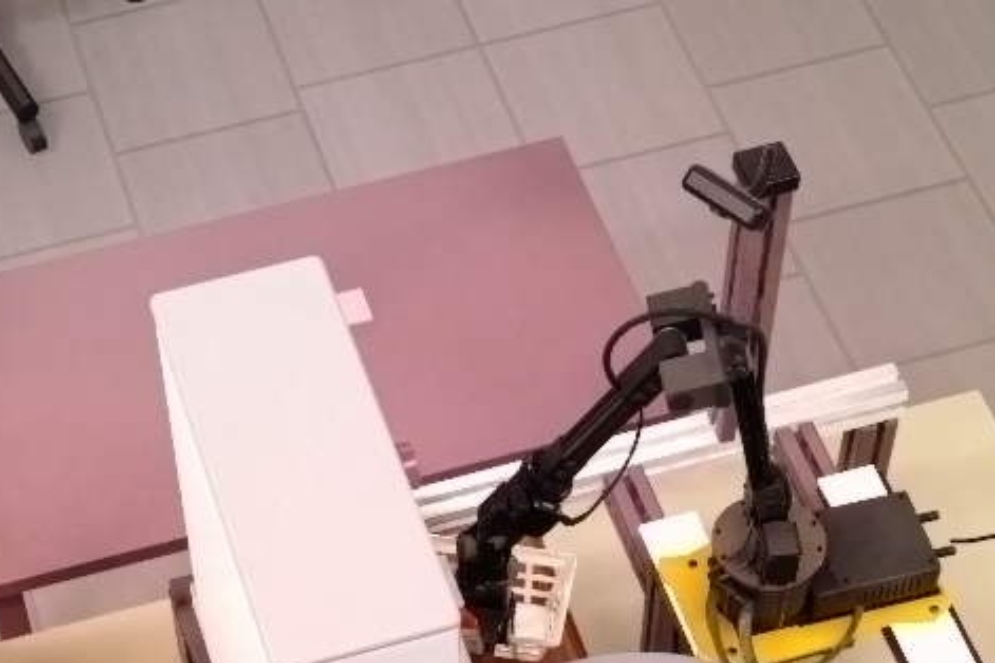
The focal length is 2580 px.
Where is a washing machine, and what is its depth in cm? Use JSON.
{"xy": [379, 647], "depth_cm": 185.7}
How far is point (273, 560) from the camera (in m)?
1.899
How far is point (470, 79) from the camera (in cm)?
406.2
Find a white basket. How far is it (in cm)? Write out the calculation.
Pixel: (529, 645)
Opposite edges: (526, 660), (544, 551)
Size in the image = sqrt((544 - 526)^2 + (660 - 551)^2) = 110 px
Physical size ≈ 10.3 cm
Distance from the camera = focal length * physical size / size in the image = 2580 * 10.3 / 110 = 241.6 cm
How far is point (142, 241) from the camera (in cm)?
290.7
